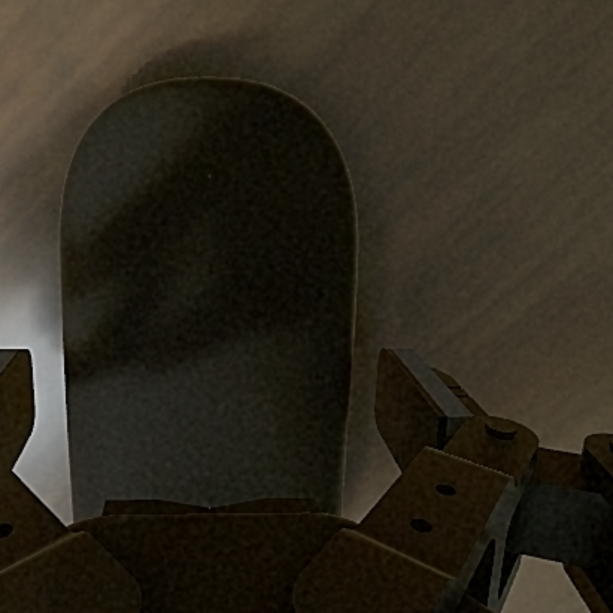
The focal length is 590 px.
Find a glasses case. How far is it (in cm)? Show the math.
Position in the image: (184, 208)
Edge pixels: (61, 301), (356, 294)
Size in pixels = √((356 - 61)² + (301 - 294)²) = 295 px
Actual size ≈ 6.6 cm
Distance = focal length · actual size / size in pixels = 590 · 6.6 / 295 = 13.2 cm
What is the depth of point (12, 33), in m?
0.14
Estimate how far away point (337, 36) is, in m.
0.15
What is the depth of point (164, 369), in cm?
12.9
